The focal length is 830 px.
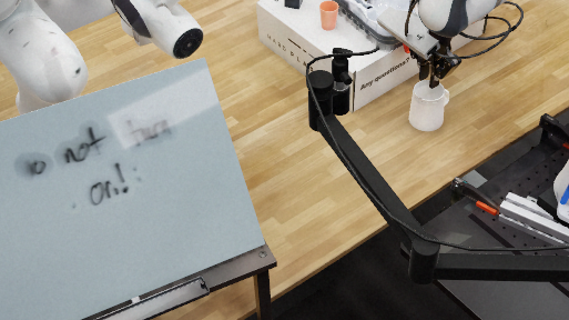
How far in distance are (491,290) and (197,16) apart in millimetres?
995

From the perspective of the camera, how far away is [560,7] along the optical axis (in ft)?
6.578

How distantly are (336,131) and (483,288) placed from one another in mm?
506

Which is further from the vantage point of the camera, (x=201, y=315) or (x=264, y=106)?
(x=264, y=106)

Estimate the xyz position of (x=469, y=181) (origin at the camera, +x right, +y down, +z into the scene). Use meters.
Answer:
(0.570, 0.066, 2.536)

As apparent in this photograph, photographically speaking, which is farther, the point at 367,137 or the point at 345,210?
the point at 367,137

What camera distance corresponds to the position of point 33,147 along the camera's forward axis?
3.796 ft

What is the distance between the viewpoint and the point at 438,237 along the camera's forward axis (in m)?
1.531

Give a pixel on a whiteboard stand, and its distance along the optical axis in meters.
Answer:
(244, 263), 1.262 meters

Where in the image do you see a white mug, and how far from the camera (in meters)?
(426, 103), 1.671 meters

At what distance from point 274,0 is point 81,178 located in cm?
82.7

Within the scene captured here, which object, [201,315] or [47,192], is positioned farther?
[201,315]

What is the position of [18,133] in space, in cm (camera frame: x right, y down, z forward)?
(-36.4, -3.6, 114.9)

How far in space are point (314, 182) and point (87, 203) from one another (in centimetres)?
56.3

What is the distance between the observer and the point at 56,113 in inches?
45.86

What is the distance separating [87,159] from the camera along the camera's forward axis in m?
1.182

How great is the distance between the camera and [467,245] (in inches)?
59.70

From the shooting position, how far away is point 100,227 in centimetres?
119.4

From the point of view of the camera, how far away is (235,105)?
1798 mm

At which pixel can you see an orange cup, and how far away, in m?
(328, 9), 1.783 m
